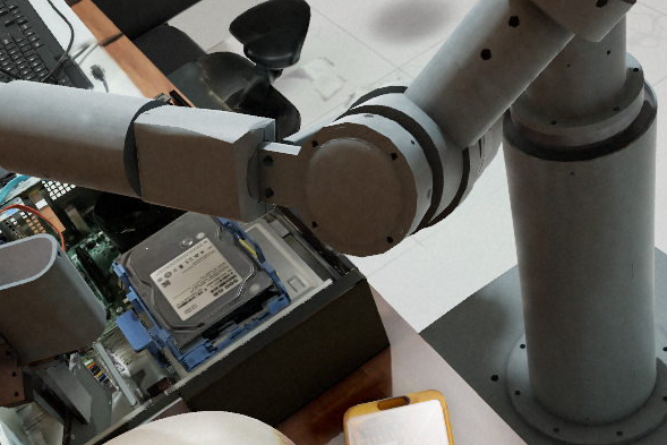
true distance the silver hard drive at x=199, y=298 to the white desk mat at x=93, y=53 ... 72.2 centimetres
the silver hard drive at x=199, y=298_width ... 11.7 centimetres
more distant: the silver hard drive at x=199, y=298 or the white desk mat at x=93, y=53 ... the white desk mat
